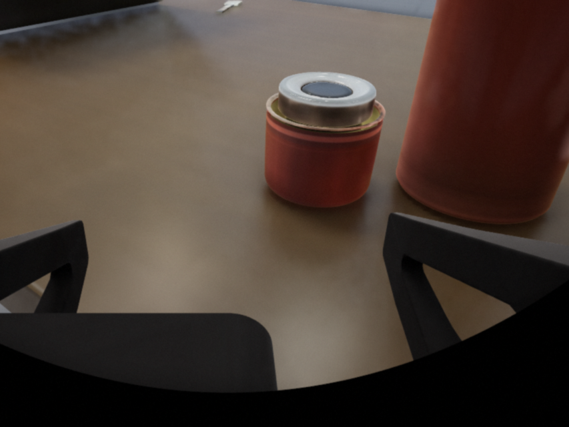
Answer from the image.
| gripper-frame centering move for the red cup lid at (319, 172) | right: 4.6 centimetres; down: 2.5 centimetres |
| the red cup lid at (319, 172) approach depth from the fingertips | 10.7 centimetres |
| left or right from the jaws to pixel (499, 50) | right |
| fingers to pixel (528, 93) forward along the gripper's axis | 9.0 centimetres |
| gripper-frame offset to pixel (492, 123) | right: 12.2 centimetres; up: 0.5 centimetres; forward: 9.5 centimetres |
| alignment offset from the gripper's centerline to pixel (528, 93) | right: 13.1 centimetres; up: 2.0 centimetres |
